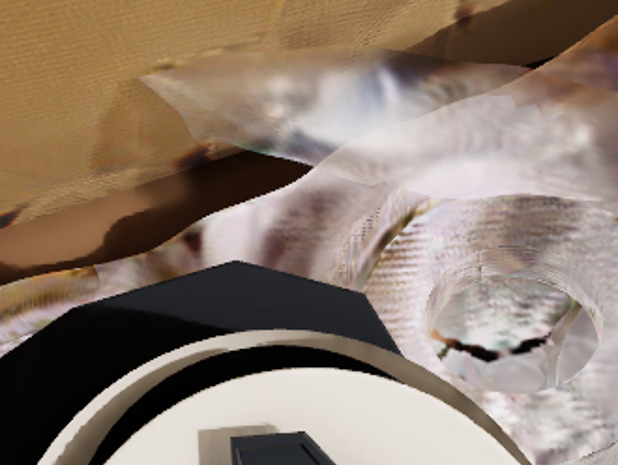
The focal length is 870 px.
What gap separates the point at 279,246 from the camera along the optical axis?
0.626 ft

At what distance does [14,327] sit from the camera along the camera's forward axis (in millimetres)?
204

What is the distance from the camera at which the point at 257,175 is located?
9.42 inches

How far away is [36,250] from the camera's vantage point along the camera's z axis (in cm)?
23.2

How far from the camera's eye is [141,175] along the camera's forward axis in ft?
0.76

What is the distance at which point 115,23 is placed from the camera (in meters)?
0.16

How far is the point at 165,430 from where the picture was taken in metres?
0.09

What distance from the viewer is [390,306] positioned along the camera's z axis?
0.18m

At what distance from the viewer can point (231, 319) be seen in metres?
0.13

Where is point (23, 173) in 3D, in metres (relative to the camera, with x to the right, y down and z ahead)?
(-0.068, -0.014, 0.204)
